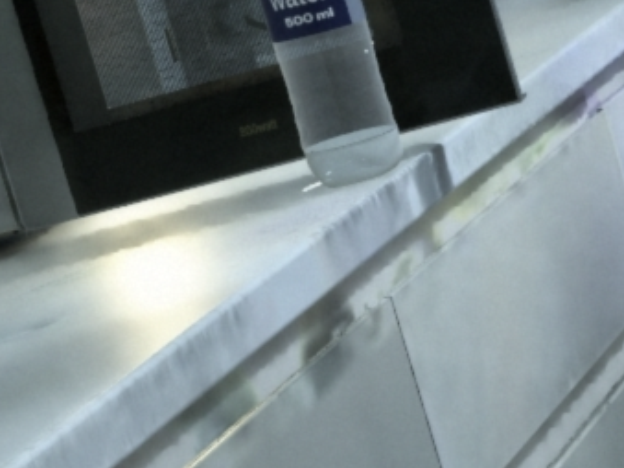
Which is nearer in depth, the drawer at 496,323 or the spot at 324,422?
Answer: The spot at 324,422.
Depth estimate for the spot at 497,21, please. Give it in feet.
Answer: 7.2 feet.
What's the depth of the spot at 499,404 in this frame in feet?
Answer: 7.3 feet.
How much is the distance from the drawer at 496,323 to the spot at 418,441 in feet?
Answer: 0.7 feet.
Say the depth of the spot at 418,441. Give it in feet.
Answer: 6.8 feet.
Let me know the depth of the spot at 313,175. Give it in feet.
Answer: 7.4 feet.
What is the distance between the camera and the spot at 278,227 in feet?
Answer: 6.7 feet.
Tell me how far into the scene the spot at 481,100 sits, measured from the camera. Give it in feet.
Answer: 7.2 feet.
